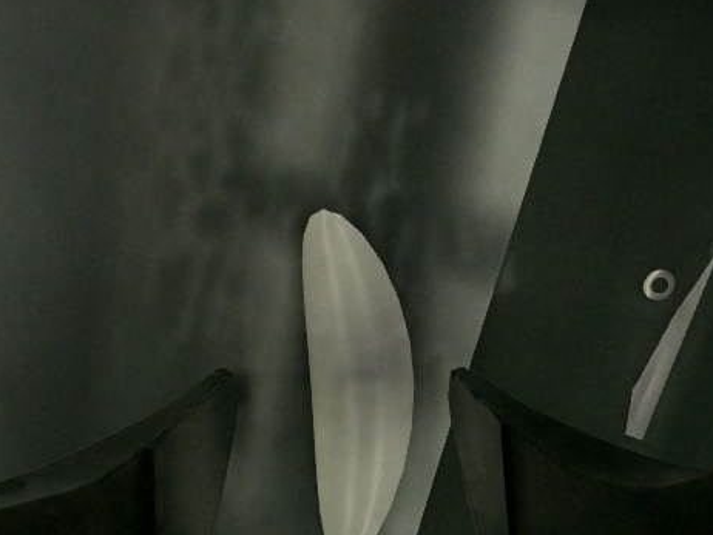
* **depth of the white crescent at (368,349):** 15.0 centimetres
* **depth at the point at (221,159):** 15.0 centimetres
* **spatial distance the point at (570,369) to the white crescent at (368,349):** 6.7 centimetres
* **the point at (570,369) observed depth:** 16.2 centimetres
* **3D distance between the point at (68,239) and the point at (349,497):** 11.5 centimetres
* **camera-to-point at (68,239) distance:** 15.5 centimetres
* **more distant of the point at (5,26) / the point at (439,521):** the point at (439,521)
